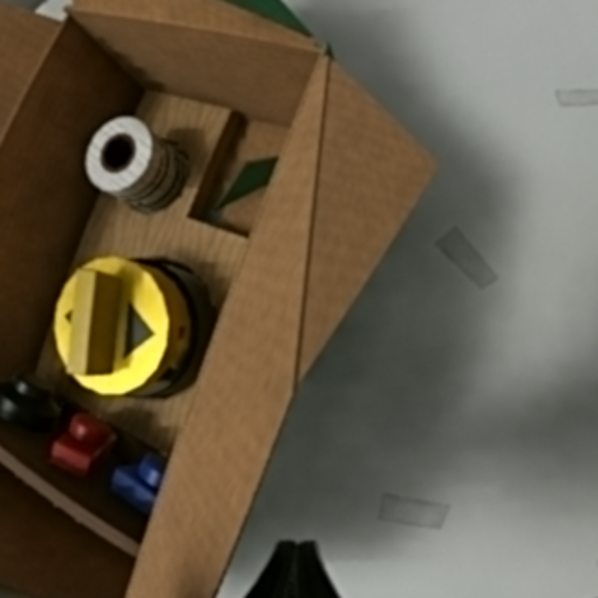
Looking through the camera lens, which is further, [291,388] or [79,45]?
[79,45]

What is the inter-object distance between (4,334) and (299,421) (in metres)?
0.15

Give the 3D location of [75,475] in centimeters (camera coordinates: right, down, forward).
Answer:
(-8.9, 7.5, 18.6)

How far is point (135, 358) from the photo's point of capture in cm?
19.2

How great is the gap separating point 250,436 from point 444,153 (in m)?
0.17

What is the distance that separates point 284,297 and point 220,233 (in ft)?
0.38

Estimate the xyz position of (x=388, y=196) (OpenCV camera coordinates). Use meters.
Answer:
(0.024, -0.027, 0.130)

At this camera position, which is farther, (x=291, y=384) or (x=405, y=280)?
(x=405, y=280)

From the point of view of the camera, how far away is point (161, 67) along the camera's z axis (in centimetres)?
21.3

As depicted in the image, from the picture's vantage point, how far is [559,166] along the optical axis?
8.46 inches

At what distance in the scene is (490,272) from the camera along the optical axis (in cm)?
21.8

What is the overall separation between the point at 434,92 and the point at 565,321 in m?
0.13

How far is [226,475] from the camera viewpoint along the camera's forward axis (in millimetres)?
115

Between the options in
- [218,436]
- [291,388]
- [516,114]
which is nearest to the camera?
[291,388]

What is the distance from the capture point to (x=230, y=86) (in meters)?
0.21

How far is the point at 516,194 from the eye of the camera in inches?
8.61

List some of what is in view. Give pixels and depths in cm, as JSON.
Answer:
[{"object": "label roll", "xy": [112, 161], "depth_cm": 21.4}, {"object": "yellow disc", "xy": [110, 319], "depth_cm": 19.0}]

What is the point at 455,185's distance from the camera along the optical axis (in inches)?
8.87
